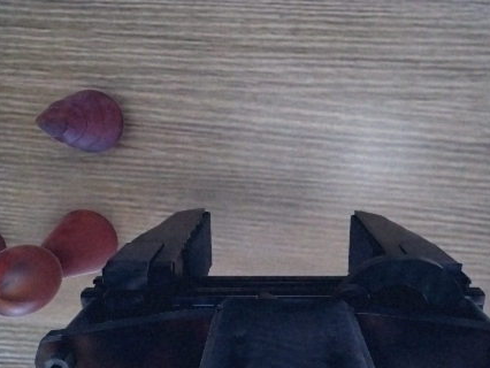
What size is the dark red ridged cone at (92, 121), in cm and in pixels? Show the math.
True span ≈ 3.8 cm
Endpoints: (49, 104), (122, 133)
Span in pixels = √((122 - 49)² + (133 - 104)²) = 79 px
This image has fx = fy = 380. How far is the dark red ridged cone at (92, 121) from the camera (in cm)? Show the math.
Depth = focal length · true span / span in pixels = 380 · 3.8 / 79 = 18.3 cm
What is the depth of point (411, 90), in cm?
20.7
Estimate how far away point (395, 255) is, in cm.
8.3
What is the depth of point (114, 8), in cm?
20.6
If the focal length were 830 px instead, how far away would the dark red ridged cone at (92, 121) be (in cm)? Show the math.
Depth = focal length · true span / span in pixels = 830 · 3.8 / 79 = 39.9 cm
